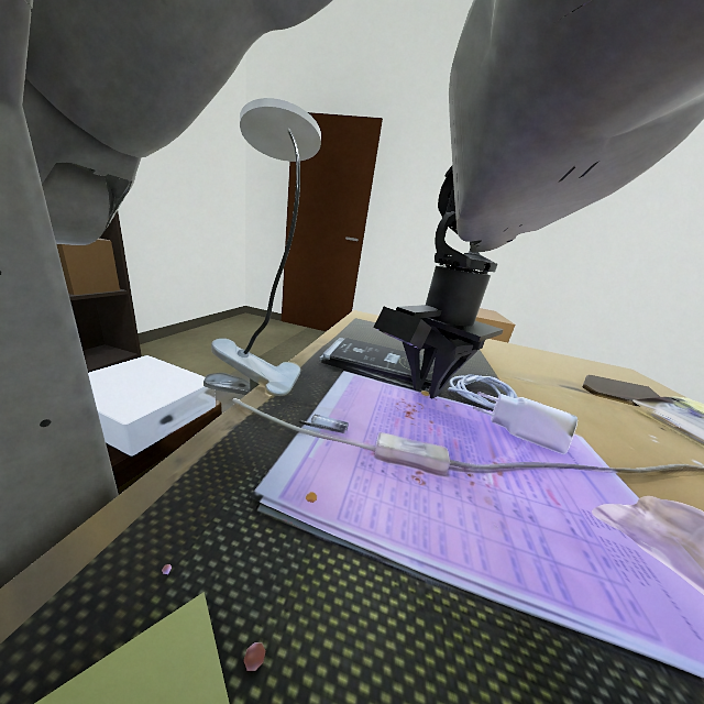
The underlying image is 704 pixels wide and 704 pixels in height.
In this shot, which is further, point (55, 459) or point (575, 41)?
point (55, 459)

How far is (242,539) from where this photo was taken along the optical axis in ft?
0.493

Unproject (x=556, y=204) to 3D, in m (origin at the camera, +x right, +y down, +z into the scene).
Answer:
(0.123, -0.090, 0.156)

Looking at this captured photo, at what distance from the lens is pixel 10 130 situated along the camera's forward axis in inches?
3.96

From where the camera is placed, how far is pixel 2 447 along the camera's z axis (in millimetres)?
122

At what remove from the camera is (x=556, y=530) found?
0.183 metres

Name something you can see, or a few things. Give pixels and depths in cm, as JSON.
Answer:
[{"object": "white charger plug", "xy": [519, 418], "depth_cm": 27.7}, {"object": "crumpled plastic wrapper", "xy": [683, 546], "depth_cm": 17.1}, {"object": "black box", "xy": [386, 358], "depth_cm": 39.7}, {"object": "stained paper forms", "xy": [594, 589], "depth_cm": 15.1}, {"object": "dark flat slab", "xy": [635, 392], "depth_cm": 46.8}, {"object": "white clamp-on lamp", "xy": [283, 125], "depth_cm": 37.0}]

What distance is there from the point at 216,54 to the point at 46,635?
34.5 centimetres

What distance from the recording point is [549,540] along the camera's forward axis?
175mm

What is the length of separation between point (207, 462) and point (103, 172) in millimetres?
284

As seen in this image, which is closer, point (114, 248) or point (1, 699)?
point (1, 699)

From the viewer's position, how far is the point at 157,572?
130 millimetres

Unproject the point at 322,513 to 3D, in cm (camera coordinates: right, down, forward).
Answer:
(-1.9, 10.5, 16.8)

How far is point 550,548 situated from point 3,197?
33.9 centimetres

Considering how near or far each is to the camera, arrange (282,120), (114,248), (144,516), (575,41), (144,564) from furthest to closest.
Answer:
1. (114,248)
2. (282,120)
3. (144,516)
4. (144,564)
5. (575,41)

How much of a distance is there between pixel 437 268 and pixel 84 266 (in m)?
1.867

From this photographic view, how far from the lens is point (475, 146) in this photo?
12.7 centimetres

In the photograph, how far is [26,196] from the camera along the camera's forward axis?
4.27 inches
